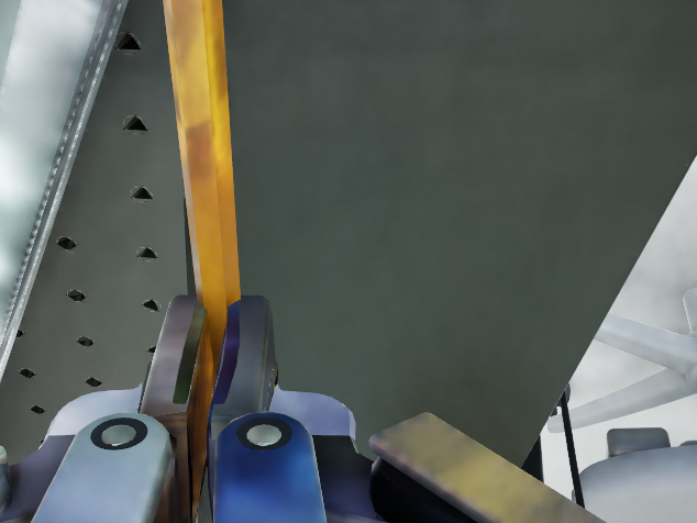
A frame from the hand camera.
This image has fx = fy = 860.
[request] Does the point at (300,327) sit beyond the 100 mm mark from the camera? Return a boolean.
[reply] true
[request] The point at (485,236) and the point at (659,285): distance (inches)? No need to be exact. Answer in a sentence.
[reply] As the crow flies, the point at (485,236) to the point at (659,285) is 47 in.
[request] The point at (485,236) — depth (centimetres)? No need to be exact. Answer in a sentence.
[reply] The point at (485,236) sits 26 cm from the camera.
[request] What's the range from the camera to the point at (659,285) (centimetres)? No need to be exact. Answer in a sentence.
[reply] From the viewpoint of this photo, the point at (659,285) is 136 cm away.
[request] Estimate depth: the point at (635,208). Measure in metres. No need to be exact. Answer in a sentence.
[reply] From the lens, the point at (635,208) is about 0.25 m away.
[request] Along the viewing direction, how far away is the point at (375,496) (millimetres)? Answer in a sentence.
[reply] The depth of the point at (375,496) is 98 mm.
